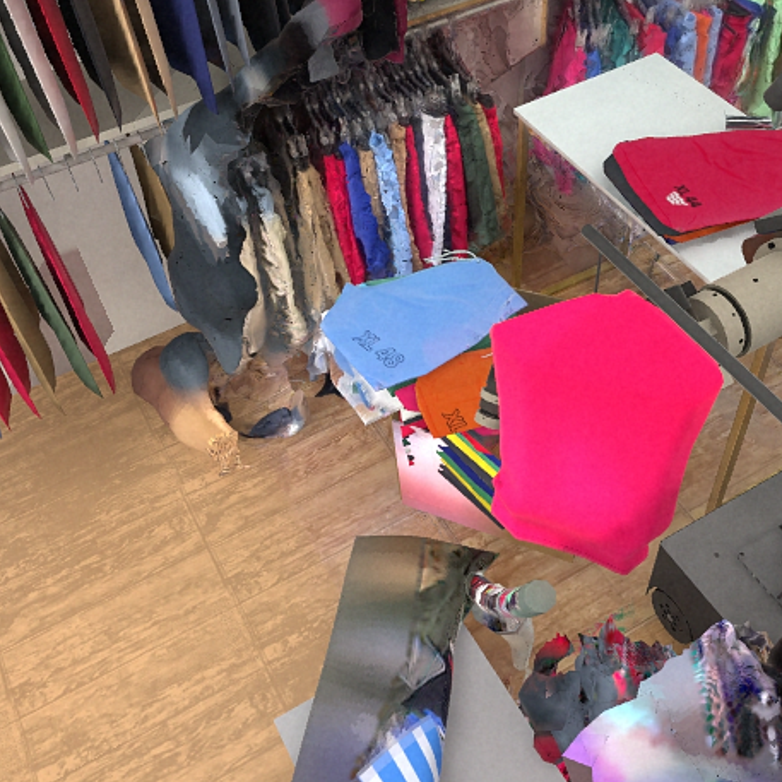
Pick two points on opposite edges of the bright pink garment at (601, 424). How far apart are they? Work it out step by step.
Physical size ~ 28.1 cm
Opposite edges: (496, 385), (689, 458)
Apparent size = sqrt((689 - 496)**2 + (458 - 385)**2) = 206 px
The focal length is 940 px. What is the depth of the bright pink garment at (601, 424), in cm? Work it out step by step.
Distance from the camera = focal length * physical size / apparent size = 940 * 28.1 / 206 = 128.2 cm
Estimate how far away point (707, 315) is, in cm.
136.2
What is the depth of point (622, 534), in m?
1.433
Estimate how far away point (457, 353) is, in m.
2.114
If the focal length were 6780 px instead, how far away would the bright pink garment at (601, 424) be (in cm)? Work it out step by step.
Distance from the camera = focal length * physical size / apparent size = 6780 * 28.1 / 206 = 924.8 cm
